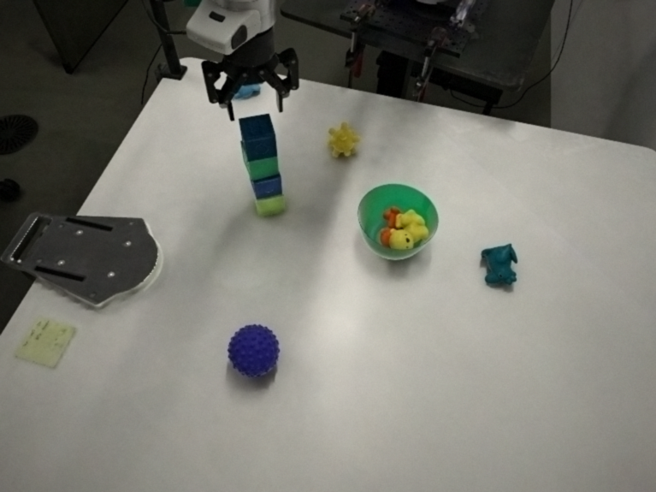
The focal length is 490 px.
Q1. Compute the depth difference, point (281,156) minus the sticky note at (55,335). Measure in mm. Just the number.
A1. 240

Q2. How far off is the grey metal plate at (103,258) from the purple ball at (245,355) (mm)? Just the number.
A2. 356

Q3. What distance is the purple ball at (245,355) from the camera at (mm)? Just the number.
A3. 773

